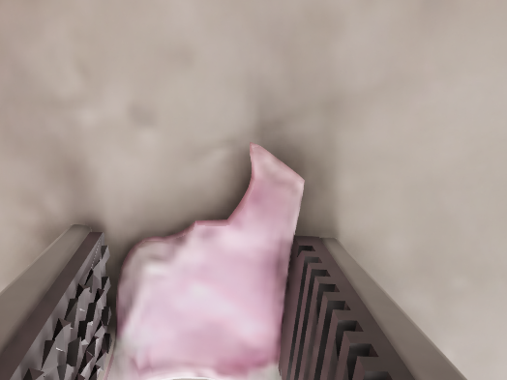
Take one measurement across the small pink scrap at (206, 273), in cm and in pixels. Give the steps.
Real size ~ 2.6 cm
Opposite edges: (121, 267), (287, 280)
Apparent size = sqrt((287 - 121)**2 + (280 - 267)**2) = 167 px
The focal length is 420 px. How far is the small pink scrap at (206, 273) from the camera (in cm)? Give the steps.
Distance from the camera = focal length * real size / apparent size = 420 * 2.6 / 167 = 6.5 cm
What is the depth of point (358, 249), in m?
0.07
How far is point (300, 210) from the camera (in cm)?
6.6
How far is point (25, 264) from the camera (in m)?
0.07
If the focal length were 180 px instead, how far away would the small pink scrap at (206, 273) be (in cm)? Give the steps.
Distance from the camera = focal length * real size / apparent size = 180 * 2.6 / 167 = 2.8 cm
